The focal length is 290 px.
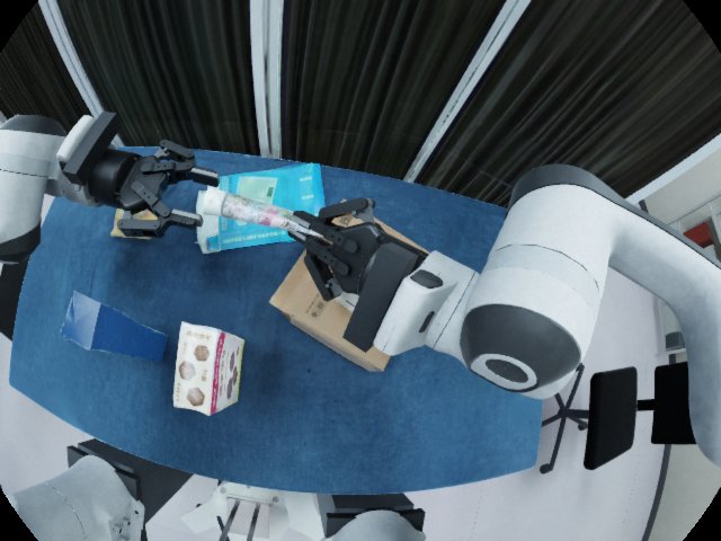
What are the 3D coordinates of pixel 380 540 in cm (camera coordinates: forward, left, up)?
(28.9, -2.8, -38.8)

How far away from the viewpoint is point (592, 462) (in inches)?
28.77

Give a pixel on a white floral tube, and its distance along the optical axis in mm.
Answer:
(247,205), 314 mm

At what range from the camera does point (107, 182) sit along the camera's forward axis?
23.9 cm

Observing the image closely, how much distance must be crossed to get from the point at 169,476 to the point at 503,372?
2.346 feet

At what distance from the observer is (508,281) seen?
0.16 meters

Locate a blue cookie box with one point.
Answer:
(113, 331)

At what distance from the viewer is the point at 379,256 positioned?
221 millimetres

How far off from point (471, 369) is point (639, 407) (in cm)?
164.1

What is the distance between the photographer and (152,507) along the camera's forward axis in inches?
13.04

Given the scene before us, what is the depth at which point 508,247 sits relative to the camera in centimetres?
17.5

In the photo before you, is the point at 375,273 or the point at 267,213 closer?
the point at 375,273

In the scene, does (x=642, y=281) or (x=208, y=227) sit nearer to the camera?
(x=642, y=281)

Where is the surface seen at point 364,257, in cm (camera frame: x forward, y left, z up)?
(30.2, -0.4, 1.4)

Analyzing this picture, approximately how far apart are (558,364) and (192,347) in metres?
0.33

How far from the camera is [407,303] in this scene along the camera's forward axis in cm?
20.7

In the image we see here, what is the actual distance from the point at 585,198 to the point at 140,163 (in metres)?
0.47

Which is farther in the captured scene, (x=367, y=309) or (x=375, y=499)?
(x=375, y=499)

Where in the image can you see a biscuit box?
(217, 355)

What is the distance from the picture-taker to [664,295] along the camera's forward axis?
14.7cm
